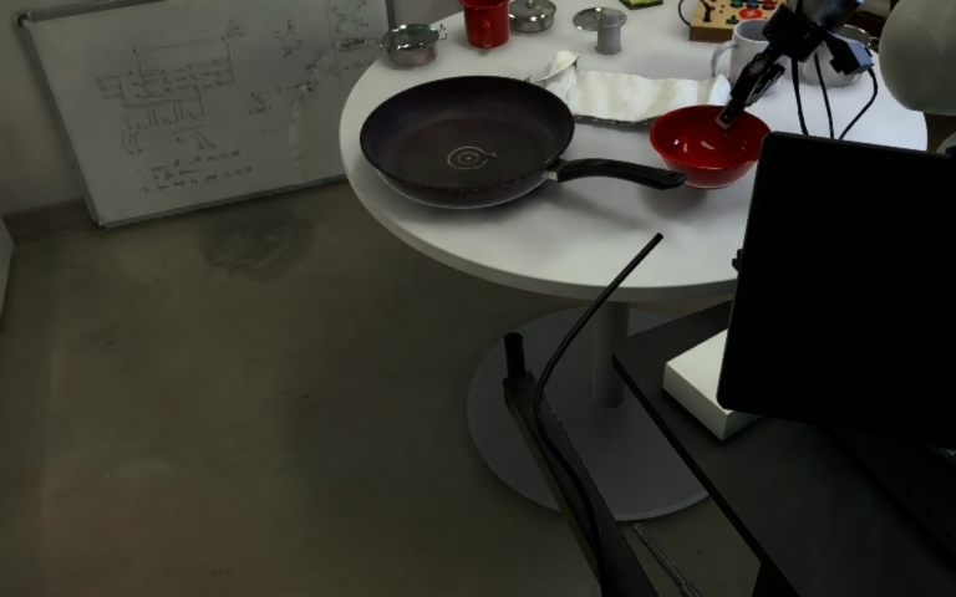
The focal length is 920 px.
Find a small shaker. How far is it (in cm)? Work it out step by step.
Position in the image: (613, 31)
Endpoints: (608, 9), (608, 54)
Size in pixels = 54 − 9 = 45 px
True size ≈ 7.6 cm
Distance = focal length × true size ÷ size in pixels = 920 × 7.6 ÷ 45 = 155.4 cm
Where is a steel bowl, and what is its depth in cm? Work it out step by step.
Position in the image: (400, 50)
Endpoints: (377, 45), (437, 45)
Size in pixels = 437 − 377 = 60 px
True size ≈ 10.8 cm
Distance = focal length × true size ÷ size in pixels = 920 × 10.8 ÷ 60 = 165.6 cm
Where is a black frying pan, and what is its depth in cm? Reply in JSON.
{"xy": [515, 128], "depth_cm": 143.3}
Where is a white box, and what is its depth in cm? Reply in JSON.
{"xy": [684, 398], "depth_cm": 95.6}
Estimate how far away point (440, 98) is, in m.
1.461
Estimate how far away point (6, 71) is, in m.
2.252
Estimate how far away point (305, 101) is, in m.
2.495
